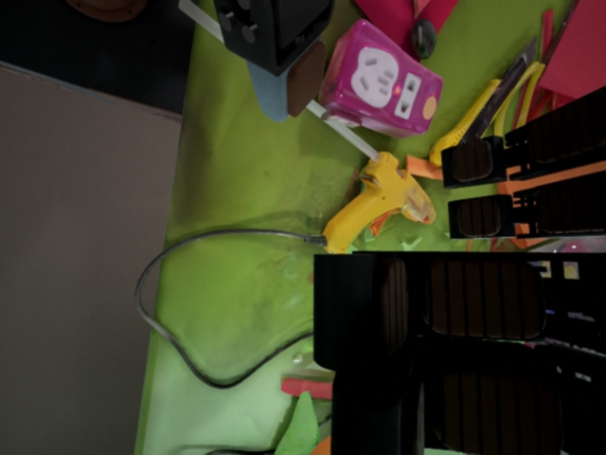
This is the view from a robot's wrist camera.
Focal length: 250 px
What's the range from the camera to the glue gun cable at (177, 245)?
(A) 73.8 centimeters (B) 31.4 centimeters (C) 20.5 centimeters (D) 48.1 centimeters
C
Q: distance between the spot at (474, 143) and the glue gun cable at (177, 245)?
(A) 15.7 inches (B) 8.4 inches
B
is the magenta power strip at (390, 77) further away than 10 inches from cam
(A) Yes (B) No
B
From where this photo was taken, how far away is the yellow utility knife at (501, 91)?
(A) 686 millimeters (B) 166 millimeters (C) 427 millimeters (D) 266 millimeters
D
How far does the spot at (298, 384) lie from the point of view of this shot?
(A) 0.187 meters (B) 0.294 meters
B
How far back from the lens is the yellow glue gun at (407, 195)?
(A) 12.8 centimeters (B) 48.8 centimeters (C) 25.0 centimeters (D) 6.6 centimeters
C
